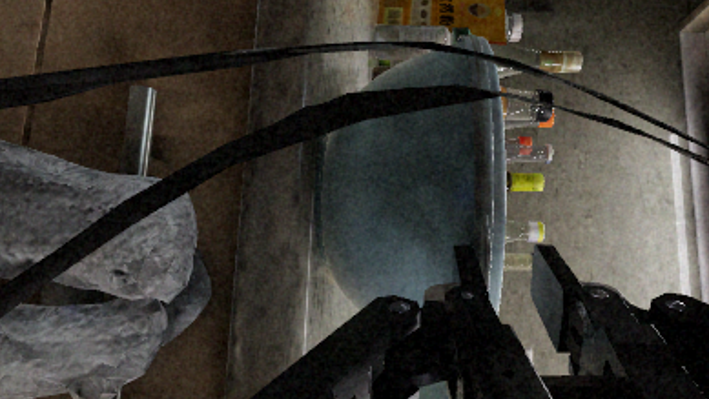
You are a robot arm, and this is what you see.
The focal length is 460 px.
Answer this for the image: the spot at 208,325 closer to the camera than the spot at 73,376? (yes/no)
No.
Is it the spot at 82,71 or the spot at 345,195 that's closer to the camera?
The spot at 82,71.
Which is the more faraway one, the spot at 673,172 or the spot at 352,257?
The spot at 673,172.
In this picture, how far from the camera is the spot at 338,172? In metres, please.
0.216 meters.
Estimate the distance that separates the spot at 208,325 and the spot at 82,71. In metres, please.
0.204 meters.
